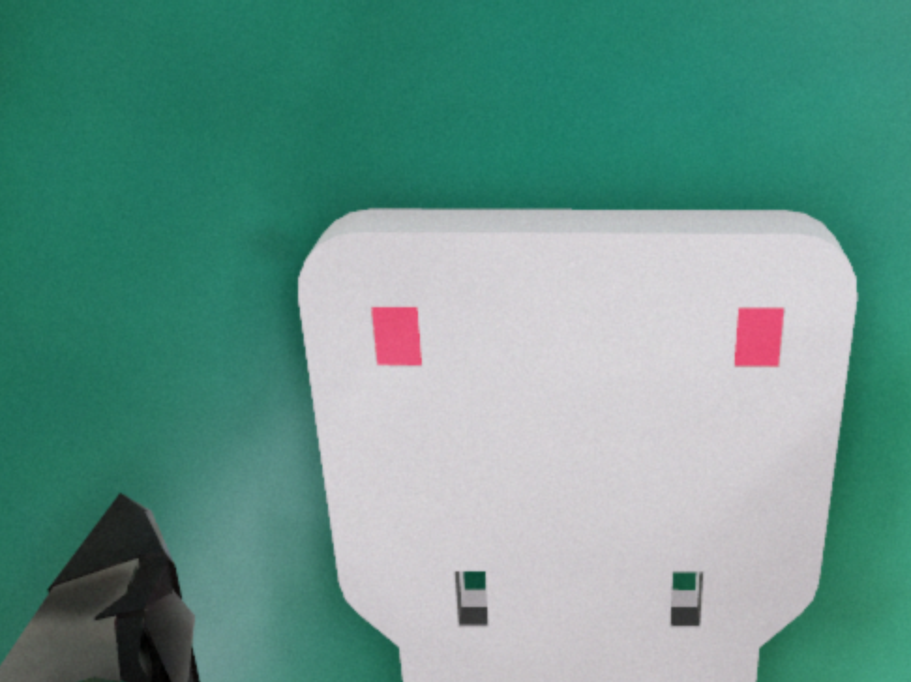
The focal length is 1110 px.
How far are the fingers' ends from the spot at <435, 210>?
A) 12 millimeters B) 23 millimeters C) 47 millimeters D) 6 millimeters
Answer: C
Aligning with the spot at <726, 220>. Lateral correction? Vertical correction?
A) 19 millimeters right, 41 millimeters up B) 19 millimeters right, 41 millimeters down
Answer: A
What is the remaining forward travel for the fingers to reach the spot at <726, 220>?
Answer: 9 millimeters
